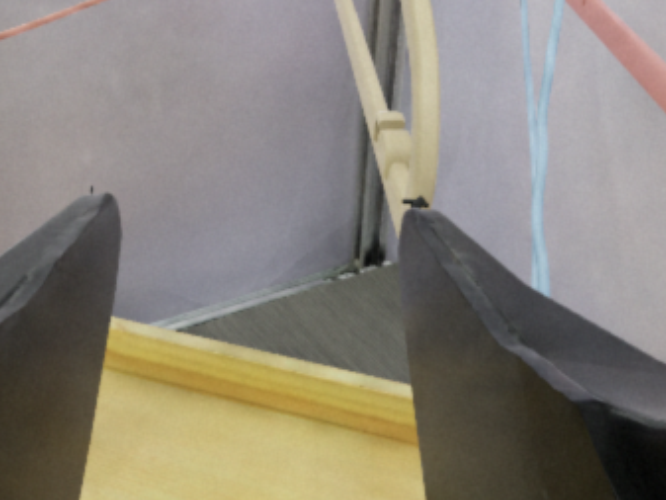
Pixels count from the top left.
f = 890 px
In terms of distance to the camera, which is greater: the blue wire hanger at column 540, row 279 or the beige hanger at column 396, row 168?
the beige hanger
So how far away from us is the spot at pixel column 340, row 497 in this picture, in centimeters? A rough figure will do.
~68 centimeters
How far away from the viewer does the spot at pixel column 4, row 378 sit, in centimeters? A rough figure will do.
~9 centimeters
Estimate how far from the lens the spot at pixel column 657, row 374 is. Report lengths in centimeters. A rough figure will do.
~9 centimeters
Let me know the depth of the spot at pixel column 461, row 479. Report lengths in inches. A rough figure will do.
~4 inches
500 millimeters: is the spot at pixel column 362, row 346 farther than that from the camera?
yes
